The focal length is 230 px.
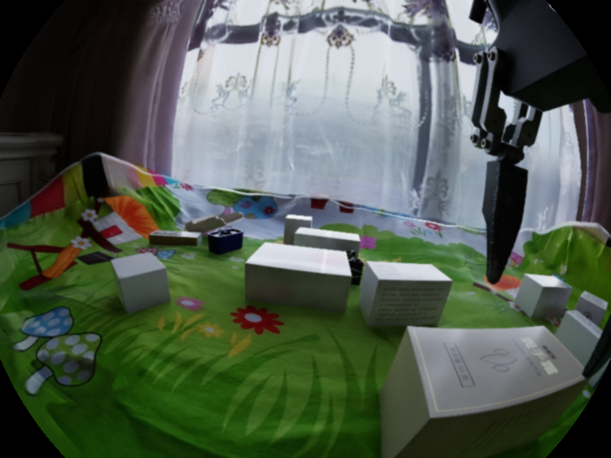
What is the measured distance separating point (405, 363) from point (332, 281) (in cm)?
9.9

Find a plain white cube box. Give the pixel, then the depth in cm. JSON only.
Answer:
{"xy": [136, 279], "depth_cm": 13.2}

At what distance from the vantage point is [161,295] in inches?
5.92

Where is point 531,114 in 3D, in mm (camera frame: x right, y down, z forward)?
(115, -59, 64)

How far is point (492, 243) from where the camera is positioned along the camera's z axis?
8.4 centimetres

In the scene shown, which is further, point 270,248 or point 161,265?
point 270,248

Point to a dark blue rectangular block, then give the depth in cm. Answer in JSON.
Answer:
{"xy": [223, 241], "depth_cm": 27.6}

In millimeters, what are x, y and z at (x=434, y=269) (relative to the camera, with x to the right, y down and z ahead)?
(111, 35, 173)

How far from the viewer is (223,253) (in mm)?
282

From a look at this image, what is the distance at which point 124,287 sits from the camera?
124mm

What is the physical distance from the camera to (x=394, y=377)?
0.08 metres

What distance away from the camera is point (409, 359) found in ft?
0.24

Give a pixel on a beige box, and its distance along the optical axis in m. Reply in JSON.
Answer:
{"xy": [459, 398], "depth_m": 0.045}

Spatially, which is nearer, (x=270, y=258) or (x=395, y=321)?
(x=395, y=321)

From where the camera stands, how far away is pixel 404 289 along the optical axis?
151mm

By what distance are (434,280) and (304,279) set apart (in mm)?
101

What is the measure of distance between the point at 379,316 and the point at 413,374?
0.10 meters

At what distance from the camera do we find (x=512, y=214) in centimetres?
7.8

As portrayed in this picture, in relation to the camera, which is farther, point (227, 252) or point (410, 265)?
point (227, 252)

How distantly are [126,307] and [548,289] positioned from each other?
1.270ft
